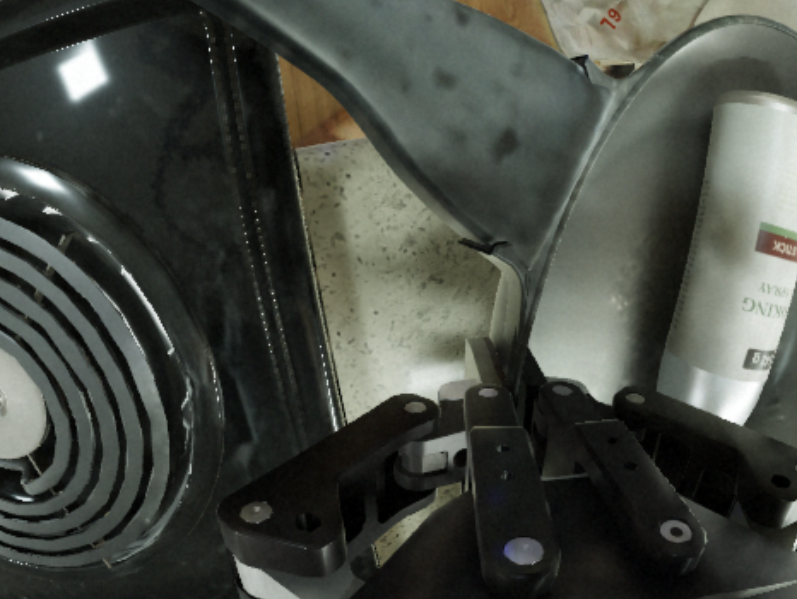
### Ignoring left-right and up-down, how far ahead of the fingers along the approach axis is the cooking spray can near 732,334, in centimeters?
Roughly 1.1 cm ahead of the tips.

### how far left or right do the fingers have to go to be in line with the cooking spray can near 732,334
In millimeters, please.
About 105 mm to the right.

